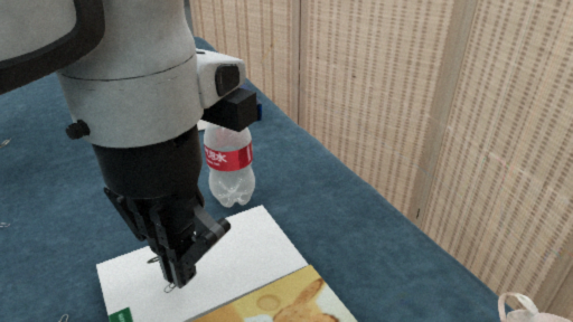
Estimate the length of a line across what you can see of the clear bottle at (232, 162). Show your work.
Actual size ≈ 5.5 cm
Opposite edges: (207, 165), (251, 161)
Apparent size = sqrt((251 - 207)^2 + (165 - 161)^2) = 44 px
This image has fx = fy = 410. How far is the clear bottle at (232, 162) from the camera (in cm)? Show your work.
Distance = focal length * actual size / apparent size = 410 * 5.5 / 44 = 51.2 cm
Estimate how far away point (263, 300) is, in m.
0.384
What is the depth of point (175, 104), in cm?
25.6
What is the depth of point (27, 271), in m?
0.450
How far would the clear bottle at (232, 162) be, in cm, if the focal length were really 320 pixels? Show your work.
Distance = focal length * actual size / apparent size = 320 * 5.5 / 44 = 40.0 cm
